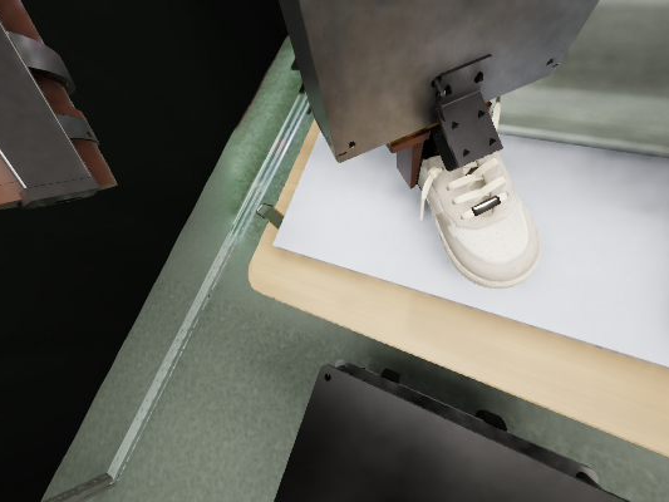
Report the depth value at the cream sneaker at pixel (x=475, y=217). 180 mm
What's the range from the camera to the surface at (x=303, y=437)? 447 mm
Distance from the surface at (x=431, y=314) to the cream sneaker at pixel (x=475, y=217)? 136 mm
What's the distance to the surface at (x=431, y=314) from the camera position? 276 mm
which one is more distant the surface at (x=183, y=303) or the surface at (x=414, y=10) The surface at (x=183, y=303)
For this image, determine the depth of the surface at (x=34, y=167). 146 mm
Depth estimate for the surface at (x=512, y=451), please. 342 mm
